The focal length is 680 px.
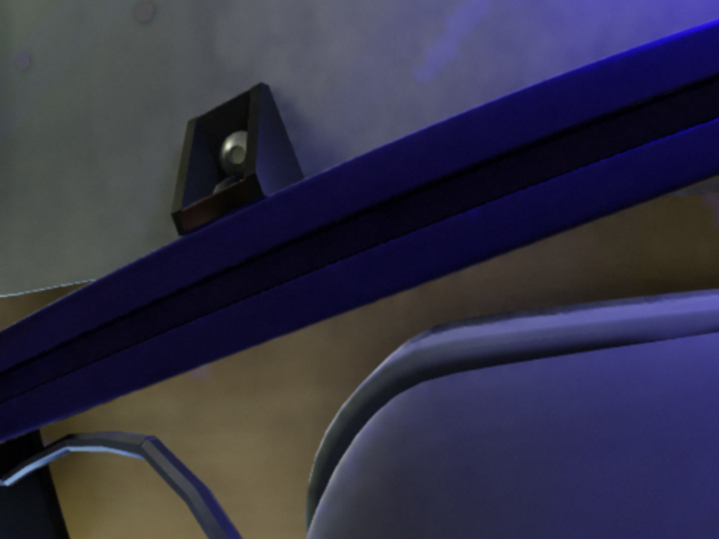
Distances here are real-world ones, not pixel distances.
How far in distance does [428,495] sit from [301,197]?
6.4 centimetres

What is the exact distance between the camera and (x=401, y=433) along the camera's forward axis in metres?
0.09

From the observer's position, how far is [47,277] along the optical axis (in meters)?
0.17

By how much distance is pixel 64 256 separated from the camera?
164mm

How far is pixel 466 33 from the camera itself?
0.13 meters

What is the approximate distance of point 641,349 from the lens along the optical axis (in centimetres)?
9.1

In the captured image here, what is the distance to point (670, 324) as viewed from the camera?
94mm

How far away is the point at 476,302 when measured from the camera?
0.14m

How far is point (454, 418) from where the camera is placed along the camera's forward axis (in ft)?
0.27

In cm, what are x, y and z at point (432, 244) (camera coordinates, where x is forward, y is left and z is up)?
(11.3, -1.2, 0.4)

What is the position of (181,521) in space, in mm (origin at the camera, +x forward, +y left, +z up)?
(171, 48, -68)

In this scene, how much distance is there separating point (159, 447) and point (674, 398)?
8.0 centimetres

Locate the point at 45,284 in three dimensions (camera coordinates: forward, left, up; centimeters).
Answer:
(16.7, 8.3, -0.3)

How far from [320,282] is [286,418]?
0.172ft

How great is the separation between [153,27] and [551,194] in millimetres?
102

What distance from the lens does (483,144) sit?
0.11 m
